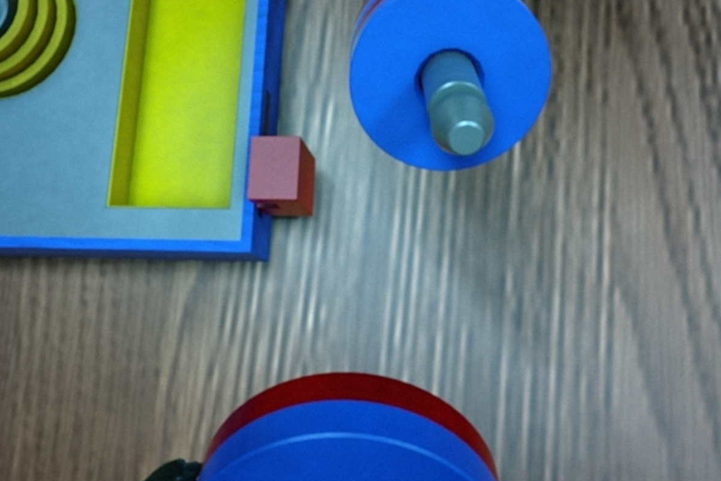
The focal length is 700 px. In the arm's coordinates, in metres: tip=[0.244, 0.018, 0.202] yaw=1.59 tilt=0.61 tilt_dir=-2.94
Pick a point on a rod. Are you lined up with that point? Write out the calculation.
Rod: at (461, 121)
Going straight down, the gripper lands at: (412, 412)
Gap right in the image ~ 0.013 m
Gap up in the image ~ 0.055 m
Image right, in the arm's axes = (cos(yaw), sin(yaw)) = (cos(1.59), sin(1.59)) = (-0.019, 1.000)
Image up, in the arm's axes = (-sin(yaw), cos(yaw)) = (-1.000, -0.019)
Move = gap right * image right + gap up * image up = 0.013 * (-0.019, 1.000) + 0.055 * (-1.000, -0.019) = (-0.055, 0.012) m
New position = tip + move = (0.244, 0.018) + (-0.055, 0.012) = (0.189, 0.030) m
Distance to move = sqrt((-0.055)**2 + 0.012**2) = 0.056 m
Lined up (within 0.02 m)? 0.056 >= 0.02, so no
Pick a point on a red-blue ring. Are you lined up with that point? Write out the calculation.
Red-blue ring: at (507, 62)
Going straight down, the gripper lands at: (412, 412)
Gap right in the image ~ 0.021 m
Gap up in the image ~ 0.074 m
Image right, in the arm's axes = (cos(yaw), sin(yaw)) = (cos(1.59), sin(1.59)) = (-0.019, 1.000)
Image up, in the arm's axes = (-sin(yaw), cos(yaw)) = (-1.000, -0.019)
Move = gap right * image right + gap up * image up = 0.021 * (-0.019, 1.000) + 0.074 * (-1.000, -0.019) = (-0.074, 0.020) m
New position = tip + move = (0.244, 0.018) + (-0.074, 0.020) = (0.170, 0.038) m
Distance to move = sqrt((-0.074)**2 + 0.020**2) = 0.077 m
Lined up (within 0.02 m)? 0.077 >= 0.02, so no
